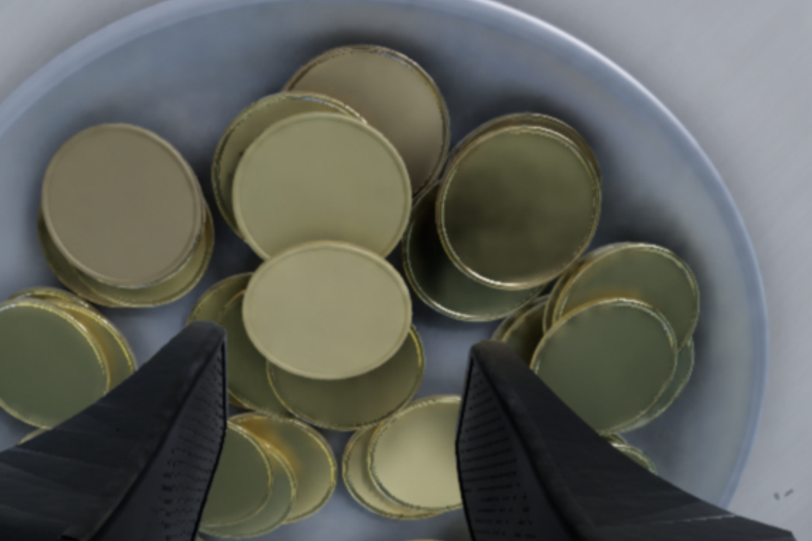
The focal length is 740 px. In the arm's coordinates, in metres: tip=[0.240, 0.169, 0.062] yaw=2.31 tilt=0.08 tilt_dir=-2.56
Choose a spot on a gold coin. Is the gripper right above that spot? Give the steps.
Gold coin: at (302, 290)
Going straight down, the gripper lands at: (346, 320)
Error right in the picture ≈ -0.009 m
Error up in the picture ≈ 0.007 m
Picture right, in the arm's axes = (cos(yaw), sin(yaw)) = (cos(2.31), sin(2.31)) = (-0.674, 0.739)
Picture up, in the arm's axes = (-sin(yaw), cos(yaw)) = (-0.739, -0.674)
Move = error right × picture right + error up × picture up = -0.009 × (-0.674, 0.739) + 0.007 × (-0.739, -0.674) = (0.001, -0.011) m
New position = tip + move = (0.240, 0.169) + (0.001, -0.011) = (0.241, 0.158) m
Length of the move = √(0.001² + (-0.011)²) = 0.011 m
Lined up (within 0.02 m)? 0.011 < 0.02, so yes
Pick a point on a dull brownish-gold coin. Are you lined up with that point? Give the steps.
Dull brownish-gold coin: at (138, 224)
Going straight down, the gripper lands at: (346, 320)
Error right in the picture ≈ -0.042 m
Error up in the picture ≈ 0.016 m
Picture right, in the arm's axes = (cos(yaw), sin(yaw)) = (cos(2.31), sin(2.31)) = (-0.674, 0.739)
Picture up, in the arm's axes = (-sin(yaw), cos(yaw)) = (-0.739, -0.674)
Move = error right × picture right + error up × picture up = -0.042 × (-0.674, 0.739) + 0.016 × (-0.739, -0.674) = (0.016, -0.042) m
New position = tip + move = (0.240, 0.169) + (0.016, -0.042) = (0.256, 0.127) m
Length of the move = √(0.016² + (-0.042)²) = 0.045 m
Lined up (within 0.02 m)? 0.045 ≥ 0.02, so no
